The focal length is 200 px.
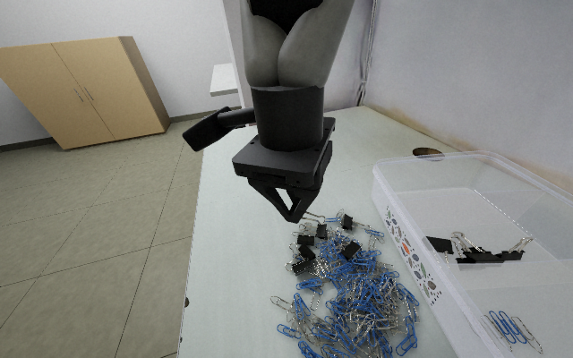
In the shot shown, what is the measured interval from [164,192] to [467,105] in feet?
6.257

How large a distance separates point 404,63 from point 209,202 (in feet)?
2.092

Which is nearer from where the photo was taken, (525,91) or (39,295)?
(525,91)

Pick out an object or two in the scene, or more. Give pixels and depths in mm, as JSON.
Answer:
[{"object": "black binder clip", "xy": [485, 259], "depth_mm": 239}]

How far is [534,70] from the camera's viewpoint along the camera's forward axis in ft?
1.057

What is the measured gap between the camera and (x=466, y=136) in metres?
0.443

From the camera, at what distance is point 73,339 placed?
2.851 ft

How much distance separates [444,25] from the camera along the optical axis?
435 millimetres

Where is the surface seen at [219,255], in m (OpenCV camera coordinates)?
(-0.101, 0.116, 0.297)

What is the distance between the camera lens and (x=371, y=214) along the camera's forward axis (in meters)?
0.336

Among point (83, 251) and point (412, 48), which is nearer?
point (412, 48)

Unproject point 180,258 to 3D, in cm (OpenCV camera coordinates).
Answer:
(-62.2, 46.5, 114.9)

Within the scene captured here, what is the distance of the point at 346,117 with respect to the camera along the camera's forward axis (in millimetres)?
687

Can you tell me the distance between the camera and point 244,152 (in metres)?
0.158

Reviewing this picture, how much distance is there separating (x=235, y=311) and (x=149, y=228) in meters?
1.438

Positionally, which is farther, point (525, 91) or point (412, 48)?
point (412, 48)

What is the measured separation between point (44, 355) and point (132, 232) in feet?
2.095

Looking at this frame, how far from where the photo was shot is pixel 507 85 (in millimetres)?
359
